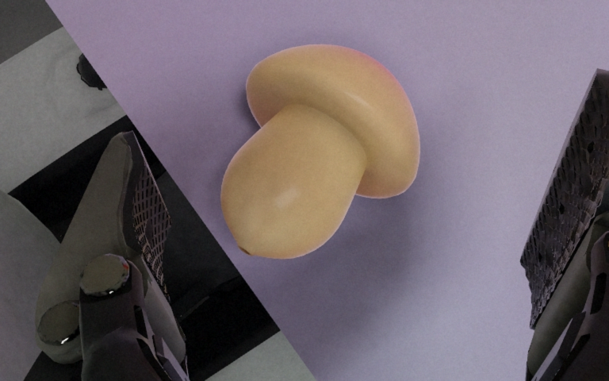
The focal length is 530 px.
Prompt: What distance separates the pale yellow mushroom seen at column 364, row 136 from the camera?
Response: 16.8 cm

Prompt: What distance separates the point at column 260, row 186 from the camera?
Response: 15.9 cm

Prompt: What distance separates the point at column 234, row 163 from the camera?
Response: 16.9 cm

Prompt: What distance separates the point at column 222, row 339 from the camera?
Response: 67.6 cm

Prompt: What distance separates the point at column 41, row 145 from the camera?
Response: 61.7 cm

